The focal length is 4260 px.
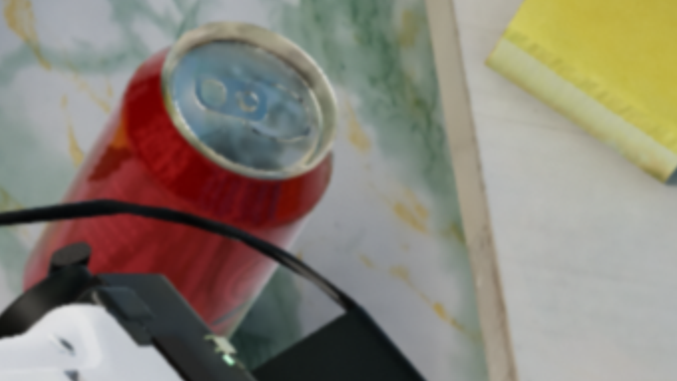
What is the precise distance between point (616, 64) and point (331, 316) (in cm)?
11.9

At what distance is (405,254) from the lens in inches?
53.83

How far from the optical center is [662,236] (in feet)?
4.339

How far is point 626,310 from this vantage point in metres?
1.298

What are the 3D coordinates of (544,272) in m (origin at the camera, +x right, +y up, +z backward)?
(0.062, -0.025, -1.294)

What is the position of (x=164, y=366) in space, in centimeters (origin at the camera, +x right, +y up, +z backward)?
(-3.6, -3.6, -87.0)

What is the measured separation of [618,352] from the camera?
1.286 meters

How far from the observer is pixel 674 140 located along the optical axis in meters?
1.322

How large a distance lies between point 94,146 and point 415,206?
17.1 centimetres

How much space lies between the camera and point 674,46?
1343 millimetres

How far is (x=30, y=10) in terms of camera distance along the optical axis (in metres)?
1.365

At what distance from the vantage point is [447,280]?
1368 mm

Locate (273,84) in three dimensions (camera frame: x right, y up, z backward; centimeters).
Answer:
(-1.9, 3.0, -122.9)

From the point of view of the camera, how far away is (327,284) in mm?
1011

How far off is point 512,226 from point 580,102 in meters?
0.053
